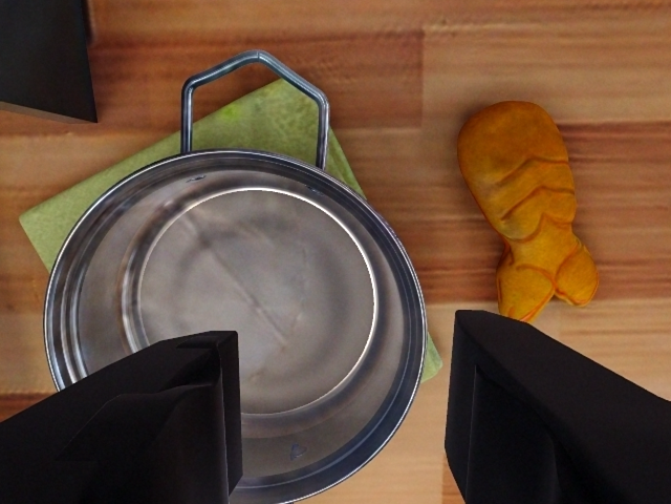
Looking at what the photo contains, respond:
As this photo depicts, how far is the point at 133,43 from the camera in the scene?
13.0 cm

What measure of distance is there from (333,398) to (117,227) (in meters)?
0.09

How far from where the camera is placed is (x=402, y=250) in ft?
0.34

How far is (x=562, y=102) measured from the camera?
0.437 ft

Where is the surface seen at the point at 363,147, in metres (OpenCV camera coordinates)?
(0.009, -0.035, 0.136)

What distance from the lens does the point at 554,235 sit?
12.3 centimetres

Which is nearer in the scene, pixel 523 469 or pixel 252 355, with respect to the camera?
pixel 523 469

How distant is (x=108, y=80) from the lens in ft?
0.43

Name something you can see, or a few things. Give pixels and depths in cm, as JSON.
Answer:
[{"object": "silver metal container", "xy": [324, 422], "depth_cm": 13.9}]

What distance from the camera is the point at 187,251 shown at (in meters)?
0.14

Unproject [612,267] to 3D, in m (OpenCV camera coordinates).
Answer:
(0.097, 0.005, 0.144)

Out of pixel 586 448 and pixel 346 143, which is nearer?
pixel 586 448

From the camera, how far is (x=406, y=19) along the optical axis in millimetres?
128

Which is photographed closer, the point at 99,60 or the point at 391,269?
the point at 391,269

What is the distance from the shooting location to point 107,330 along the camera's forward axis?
0.13m

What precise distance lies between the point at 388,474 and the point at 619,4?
180 mm

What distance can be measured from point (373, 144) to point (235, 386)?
9.5cm

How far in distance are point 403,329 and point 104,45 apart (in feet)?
0.42
